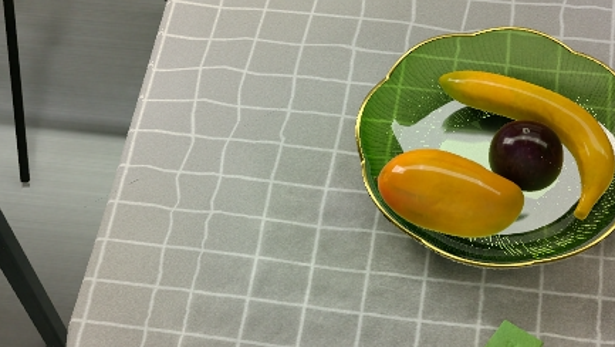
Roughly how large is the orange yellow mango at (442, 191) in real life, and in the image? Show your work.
True size ≈ 11.6 cm
Edges: (382, 169), (515, 219)
Apparent size = √((515 - 382)² + (219 - 169)²) = 142 px
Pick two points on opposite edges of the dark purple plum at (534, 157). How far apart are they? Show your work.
True size ≈ 6.3 cm
Edges: (495, 133), (559, 173)
Apparent size = √((559 - 495)² + (173 - 133)²) = 75 px
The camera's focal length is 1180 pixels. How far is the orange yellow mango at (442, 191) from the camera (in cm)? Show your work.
Distance from the camera = focal length · true size / apparent size = 1180 · 11.6 / 142 = 96.4 cm
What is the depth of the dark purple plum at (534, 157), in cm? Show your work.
Distance from the camera = focal length · true size / apparent size = 1180 · 6.3 / 75 = 99.1 cm
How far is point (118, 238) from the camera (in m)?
1.013
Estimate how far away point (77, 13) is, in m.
2.147
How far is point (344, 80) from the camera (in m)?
1.092
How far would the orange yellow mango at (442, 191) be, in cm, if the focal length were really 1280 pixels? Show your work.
Distance from the camera = focal length · true size / apparent size = 1280 · 11.6 / 142 = 104.6 cm
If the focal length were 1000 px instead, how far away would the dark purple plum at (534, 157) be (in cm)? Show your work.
Distance from the camera = focal length · true size / apparent size = 1000 · 6.3 / 75 = 84.0 cm
